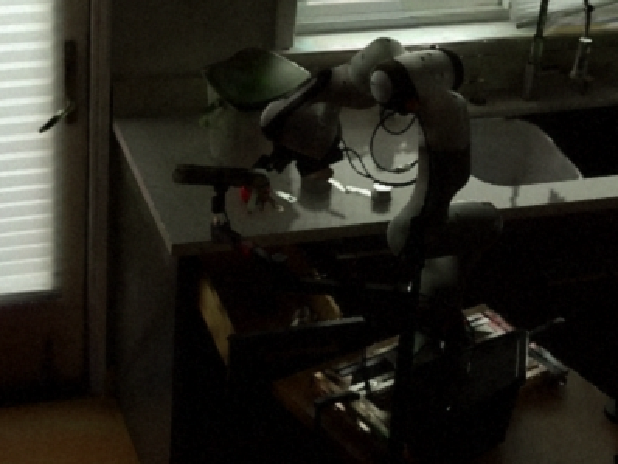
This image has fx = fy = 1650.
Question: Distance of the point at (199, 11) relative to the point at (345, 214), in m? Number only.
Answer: 0.70

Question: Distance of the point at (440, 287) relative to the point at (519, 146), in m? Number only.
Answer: 1.20

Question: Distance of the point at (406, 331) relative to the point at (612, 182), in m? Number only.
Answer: 1.27

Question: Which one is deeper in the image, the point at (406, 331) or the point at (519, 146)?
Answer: point at (519, 146)

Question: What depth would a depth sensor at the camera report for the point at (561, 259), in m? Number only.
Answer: 4.28

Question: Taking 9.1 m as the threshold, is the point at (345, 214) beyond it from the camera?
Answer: no

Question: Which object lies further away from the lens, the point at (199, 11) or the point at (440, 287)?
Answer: point at (199, 11)

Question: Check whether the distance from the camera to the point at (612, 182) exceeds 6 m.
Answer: no

